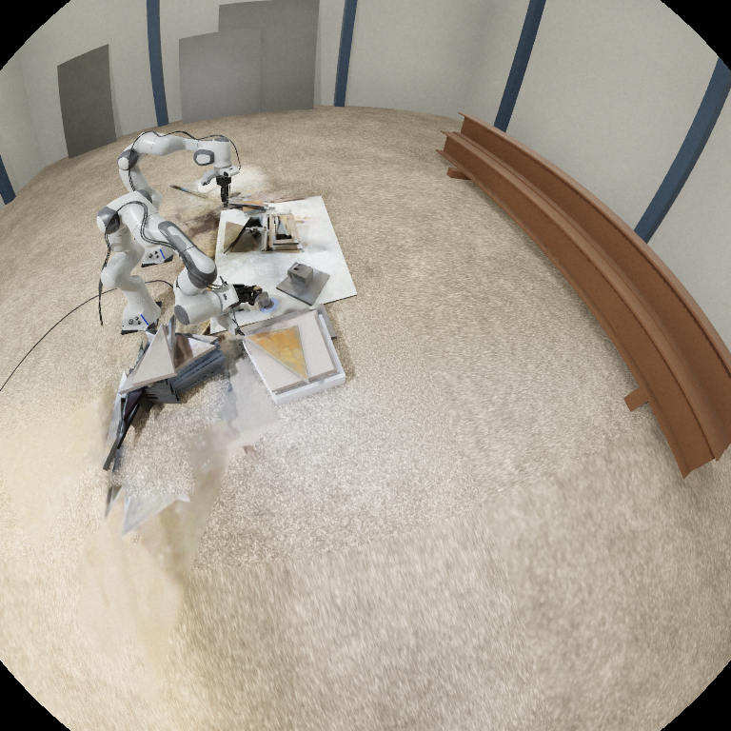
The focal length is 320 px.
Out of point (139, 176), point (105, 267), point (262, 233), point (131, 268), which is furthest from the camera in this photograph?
point (262, 233)

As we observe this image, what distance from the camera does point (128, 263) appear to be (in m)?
1.029

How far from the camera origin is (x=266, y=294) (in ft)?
4.460

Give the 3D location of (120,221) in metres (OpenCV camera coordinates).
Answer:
(-0.791, -0.466, 0.761)

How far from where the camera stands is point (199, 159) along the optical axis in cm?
110.6

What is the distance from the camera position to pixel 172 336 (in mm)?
1047

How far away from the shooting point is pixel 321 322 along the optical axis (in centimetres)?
129.5

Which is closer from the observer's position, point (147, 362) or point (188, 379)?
point (147, 362)

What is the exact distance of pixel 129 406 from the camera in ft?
3.074

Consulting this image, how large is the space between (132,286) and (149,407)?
0.523m

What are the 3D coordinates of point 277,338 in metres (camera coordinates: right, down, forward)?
(-0.327, -0.101, 1.168)

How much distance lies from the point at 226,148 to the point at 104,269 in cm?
72.9

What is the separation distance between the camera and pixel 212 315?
0.935 meters

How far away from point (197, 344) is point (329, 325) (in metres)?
0.563

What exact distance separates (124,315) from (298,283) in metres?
0.873

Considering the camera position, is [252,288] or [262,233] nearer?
[252,288]

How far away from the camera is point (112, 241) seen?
2.897ft
